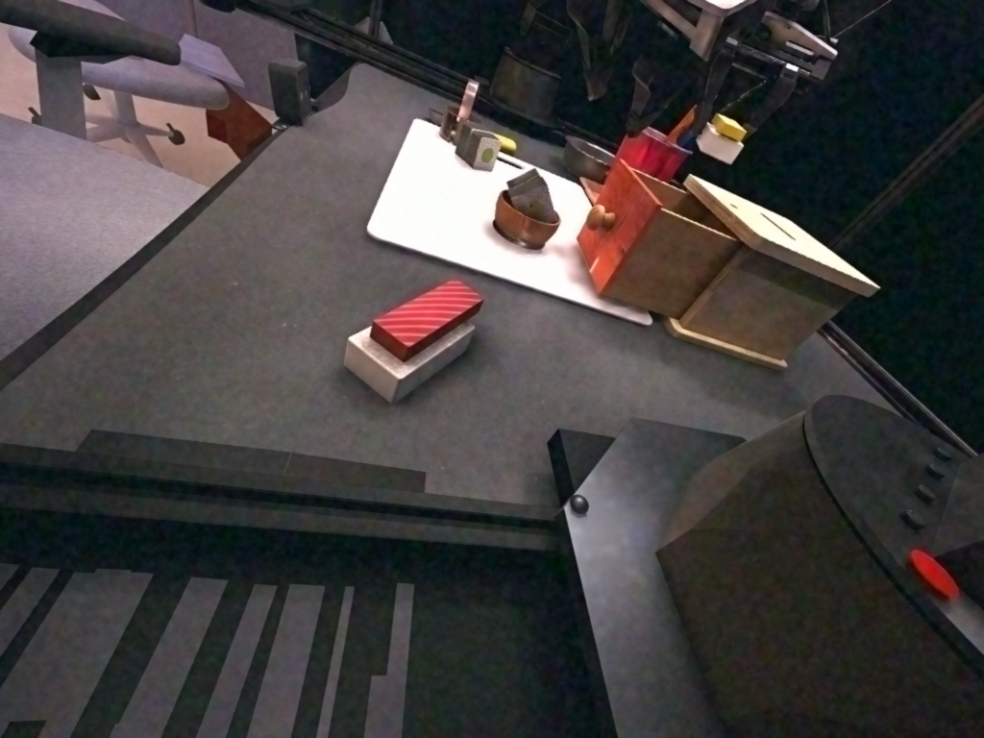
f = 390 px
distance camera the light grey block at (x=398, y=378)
19.3cm or so.
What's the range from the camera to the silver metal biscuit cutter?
52.7cm, roughly.
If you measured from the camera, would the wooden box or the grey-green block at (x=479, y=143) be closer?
The closer one is the wooden box.
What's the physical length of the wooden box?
I'd guess 25.6cm.
